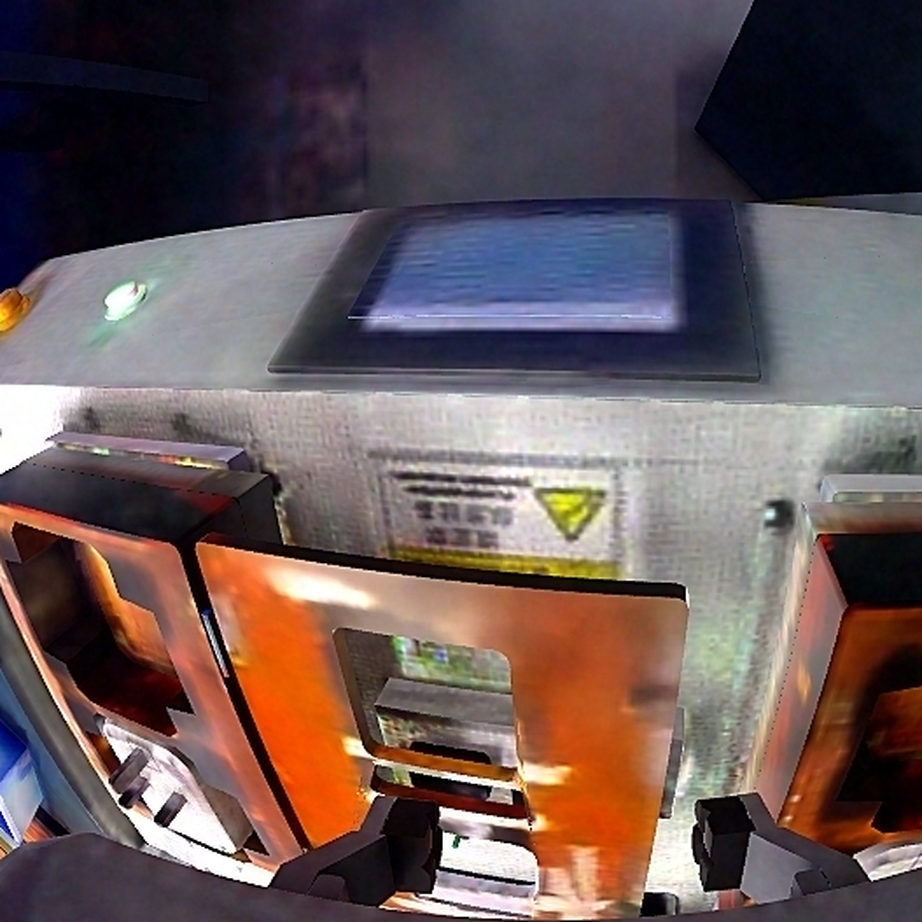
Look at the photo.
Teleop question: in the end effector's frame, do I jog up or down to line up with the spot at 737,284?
up
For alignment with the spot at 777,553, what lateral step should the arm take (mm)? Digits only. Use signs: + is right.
68
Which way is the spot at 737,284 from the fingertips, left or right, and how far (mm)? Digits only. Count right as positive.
59
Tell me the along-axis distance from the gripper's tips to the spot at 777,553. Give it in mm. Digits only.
64
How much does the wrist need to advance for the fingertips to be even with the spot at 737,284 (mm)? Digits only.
79
